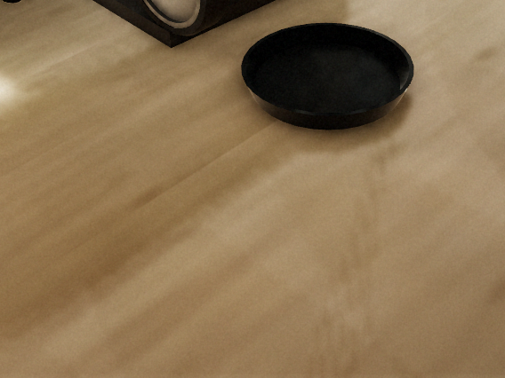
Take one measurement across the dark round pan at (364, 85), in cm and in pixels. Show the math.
Actual size ≈ 21.8 cm
Opposite edges: (242, 76), (413, 76)
Size in the image = 413 - 242 = 171 px
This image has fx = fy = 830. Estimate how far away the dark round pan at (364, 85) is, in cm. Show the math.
Depth = focal length * actual size / size in the image = 830 * 21.8 / 171 = 105.8 cm
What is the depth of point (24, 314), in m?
0.786
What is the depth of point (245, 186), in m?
0.930
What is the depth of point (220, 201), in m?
0.910
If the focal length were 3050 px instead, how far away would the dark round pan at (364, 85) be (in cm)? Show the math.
Depth = focal length * actual size / size in the image = 3050 * 21.8 / 171 = 388.8 cm
